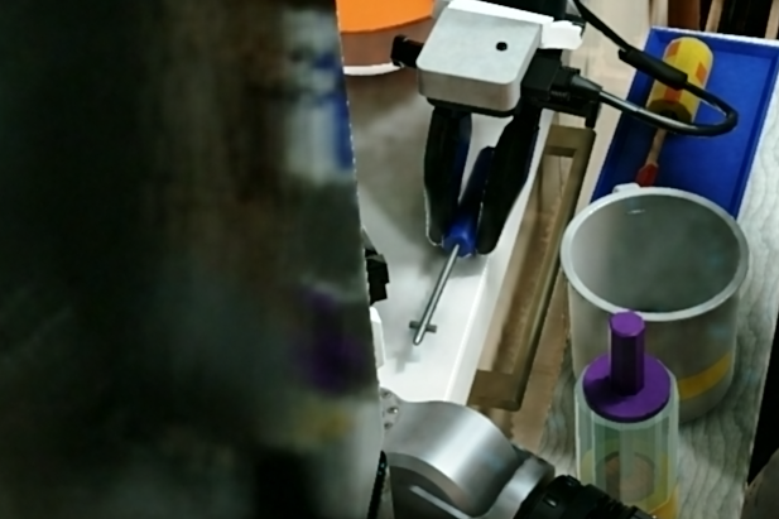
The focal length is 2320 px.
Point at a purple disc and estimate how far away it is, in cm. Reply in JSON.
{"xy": [615, 384], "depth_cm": 104.4}
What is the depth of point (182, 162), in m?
0.544
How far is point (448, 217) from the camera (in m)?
1.110
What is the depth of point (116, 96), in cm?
49.4
